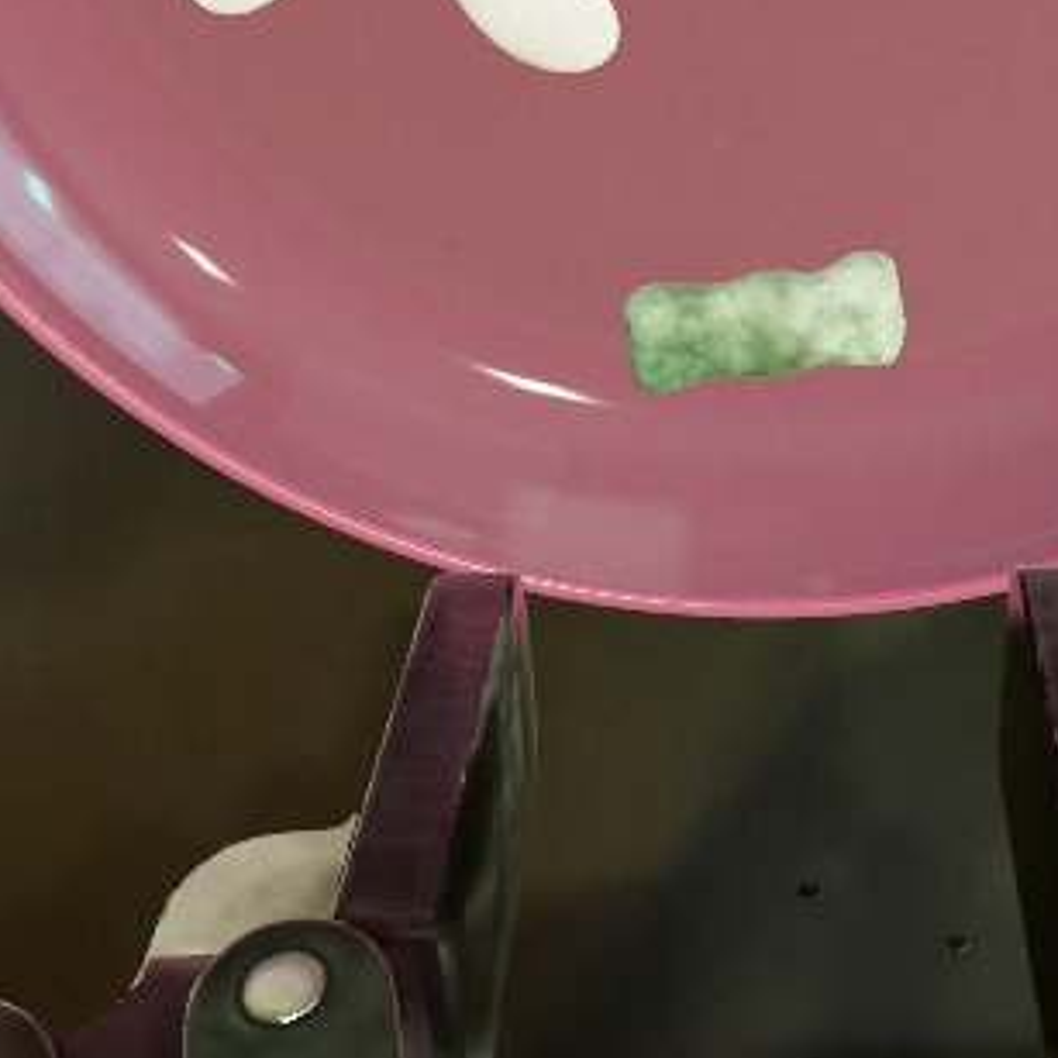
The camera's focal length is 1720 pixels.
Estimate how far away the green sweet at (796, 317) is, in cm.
18.4
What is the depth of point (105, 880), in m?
0.23
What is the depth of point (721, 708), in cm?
22.1
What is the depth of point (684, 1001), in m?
0.25
